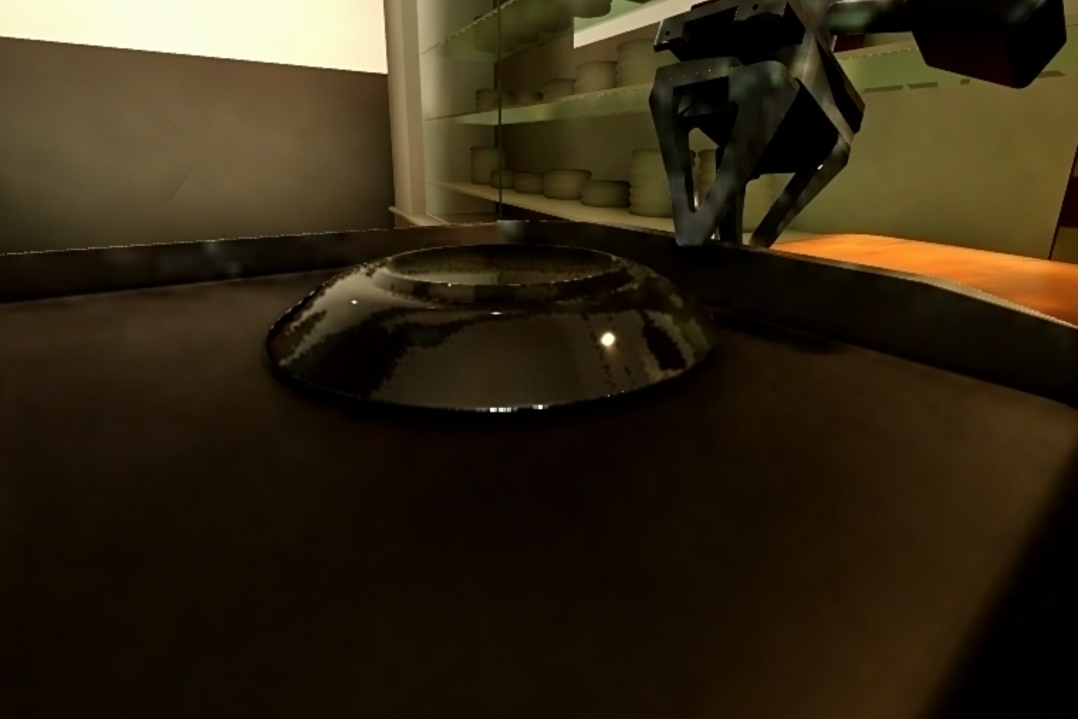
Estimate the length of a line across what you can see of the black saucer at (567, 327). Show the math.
Actual span ≈ 13.9 cm
Edges: (270, 329), (718, 329)
Span in pixels = 718 - 270 = 448 px
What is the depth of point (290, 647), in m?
0.064
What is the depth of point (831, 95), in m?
0.243
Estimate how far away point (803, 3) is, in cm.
23.1
